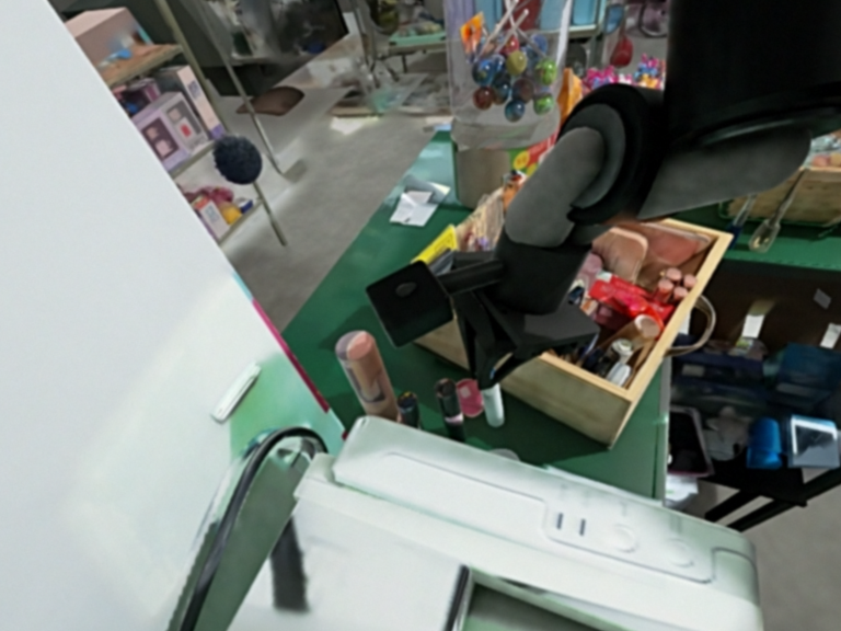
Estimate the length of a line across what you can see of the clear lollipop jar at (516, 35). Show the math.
Real span: about 15.8 cm
Endpoints: (445, 35), (568, 35)
Span in pixels = 568 - 445 = 123 px
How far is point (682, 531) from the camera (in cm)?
18.5
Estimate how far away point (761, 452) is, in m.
0.87
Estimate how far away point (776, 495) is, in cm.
91.3
